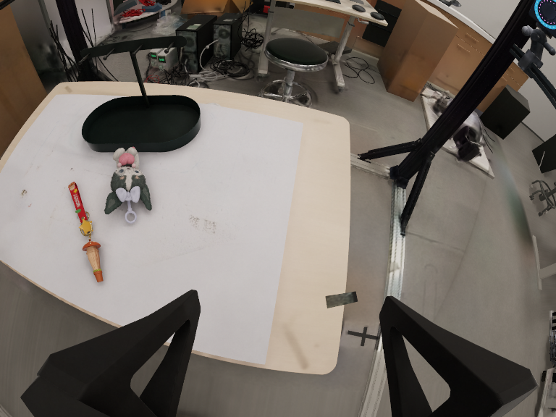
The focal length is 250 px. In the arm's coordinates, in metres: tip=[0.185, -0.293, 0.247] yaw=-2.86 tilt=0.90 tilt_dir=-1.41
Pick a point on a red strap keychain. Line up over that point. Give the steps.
Red strap keychain: at (93, 255)
Going straight down, the gripper lands at: (255, 319)
Offset right in the image ≈ -0.281 m
Offset up in the image ≈ 0.053 m
Image right, in the arm's axes = (cos(yaw), sin(yaw)) = (cos(-2.86), sin(-2.86)) = (-0.961, -0.278)
Image up, in the arm's axes = (-sin(yaw), cos(yaw)) = (0.278, -0.961)
Move = offset right × image right + offset up × image up = -0.281 × (-0.961, -0.278) + 0.053 × (0.278, -0.961) = (0.285, 0.027) m
New position = tip + move = (0.185, -0.293) + (0.285, 0.027) = (0.470, -0.266) m
Length of the move = √(0.285² + 0.027²) = 0.286 m
Already lined up (within 0.02 m)? 0.286 ≥ 0.02, so no
